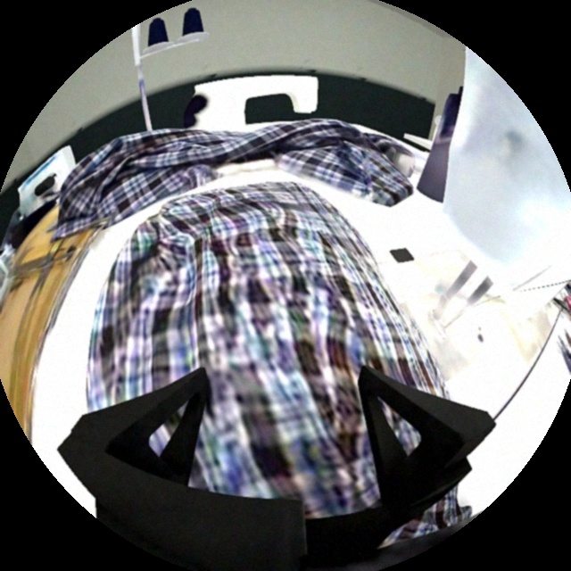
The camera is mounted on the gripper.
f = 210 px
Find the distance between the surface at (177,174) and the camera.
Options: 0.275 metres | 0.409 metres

0.275 metres

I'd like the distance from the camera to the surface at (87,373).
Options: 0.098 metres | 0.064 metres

0.098 metres

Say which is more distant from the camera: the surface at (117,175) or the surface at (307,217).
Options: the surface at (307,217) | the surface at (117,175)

the surface at (117,175)

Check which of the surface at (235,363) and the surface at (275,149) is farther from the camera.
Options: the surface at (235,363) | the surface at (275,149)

the surface at (275,149)

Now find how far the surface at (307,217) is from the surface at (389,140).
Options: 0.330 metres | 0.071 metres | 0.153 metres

0.330 metres

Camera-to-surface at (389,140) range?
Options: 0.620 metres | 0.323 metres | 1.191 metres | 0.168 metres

0.323 metres

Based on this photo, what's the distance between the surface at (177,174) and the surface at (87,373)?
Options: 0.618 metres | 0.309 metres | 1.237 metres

0.309 metres

